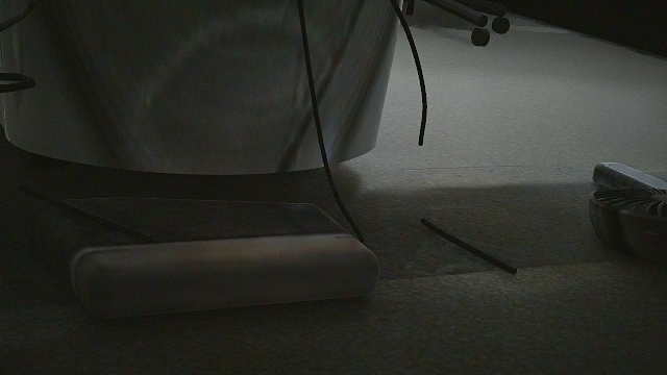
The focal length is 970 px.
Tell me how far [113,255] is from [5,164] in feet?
1.54

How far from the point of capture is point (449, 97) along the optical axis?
212.7cm

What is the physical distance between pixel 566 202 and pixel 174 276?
0.74 meters

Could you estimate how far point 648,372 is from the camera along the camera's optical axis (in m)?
0.95

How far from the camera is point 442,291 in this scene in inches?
42.64

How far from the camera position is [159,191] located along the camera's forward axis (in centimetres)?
129.9

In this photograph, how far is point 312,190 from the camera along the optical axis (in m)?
1.38

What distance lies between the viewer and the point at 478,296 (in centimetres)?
108.1

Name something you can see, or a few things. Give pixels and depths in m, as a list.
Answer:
- long grey rounded bar (211, 254): 0.970 m

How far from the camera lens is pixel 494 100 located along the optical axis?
2.15 meters

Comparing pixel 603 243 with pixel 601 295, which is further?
pixel 603 243

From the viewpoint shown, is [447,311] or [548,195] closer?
[447,311]

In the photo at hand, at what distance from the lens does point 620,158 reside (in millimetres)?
1769

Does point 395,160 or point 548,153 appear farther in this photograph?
point 548,153

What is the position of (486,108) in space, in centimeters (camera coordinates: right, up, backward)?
(32.5, 16.7, -205.5)

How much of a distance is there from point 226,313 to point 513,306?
1.050 ft

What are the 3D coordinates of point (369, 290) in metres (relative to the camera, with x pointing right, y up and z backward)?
(0.038, -0.109, -1.029)

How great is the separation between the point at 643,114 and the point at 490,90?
1.148 feet
